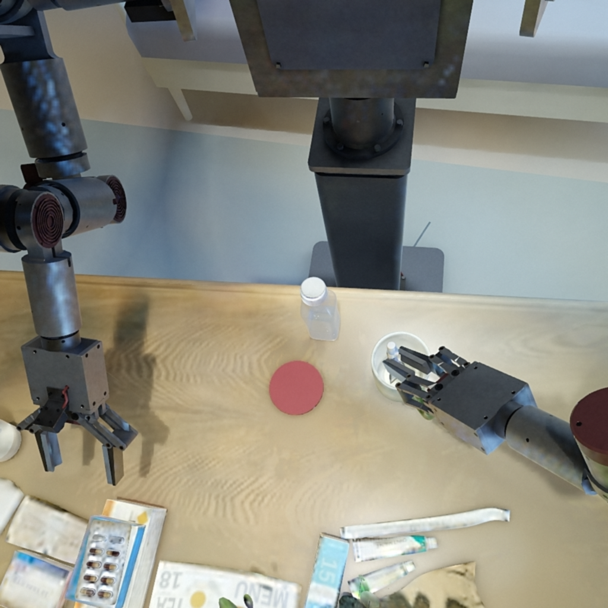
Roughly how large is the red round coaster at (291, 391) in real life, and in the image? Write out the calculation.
True span ≈ 9.0 cm
Edges: (296, 360), (296, 415)
Apparent span = 415 − 360 = 55 px
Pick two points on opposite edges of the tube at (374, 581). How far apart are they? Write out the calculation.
True span ≈ 8.5 cm
Edges: (350, 590), (407, 570)
Apparent span = √((407 − 350)² + (590 − 570)²) = 60 px
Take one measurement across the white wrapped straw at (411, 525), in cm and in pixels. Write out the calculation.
True span ≈ 24.0 cm
Edges: (340, 534), (509, 513)
Apparent span = √((509 − 340)² + (534 − 513)²) = 170 px
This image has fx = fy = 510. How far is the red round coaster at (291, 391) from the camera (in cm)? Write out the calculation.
Depth = focal length × true span ÷ apparent span = 510 × 9.0 ÷ 55 = 83.5 cm
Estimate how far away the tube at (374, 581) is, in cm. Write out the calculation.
Depth = focal length × true span ÷ apparent span = 510 × 8.5 ÷ 60 = 72.2 cm
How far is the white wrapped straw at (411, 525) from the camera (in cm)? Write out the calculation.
Depth = focal length × true span ÷ apparent span = 510 × 24.0 ÷ 170 = 72.0 cm
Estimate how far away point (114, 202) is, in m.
0.78
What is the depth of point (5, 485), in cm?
83.9
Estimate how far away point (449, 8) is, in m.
0.56
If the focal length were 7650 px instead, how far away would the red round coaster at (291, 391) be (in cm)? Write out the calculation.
Depth = focal length × true span ÷ apparent span = 7650 × 9.0 ÷ 55 = 1251.8 cm
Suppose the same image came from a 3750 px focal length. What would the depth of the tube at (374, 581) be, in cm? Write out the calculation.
Depth = focal length × true span ÷ apparent span = 3750 × 8.5 ÷ 60 = 531.2 cm
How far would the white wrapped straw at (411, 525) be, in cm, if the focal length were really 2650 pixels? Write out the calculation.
Depth = focal length × true span ÷ apparent span = 2650 × 24.0 ÷ 170 = 374.1 cm
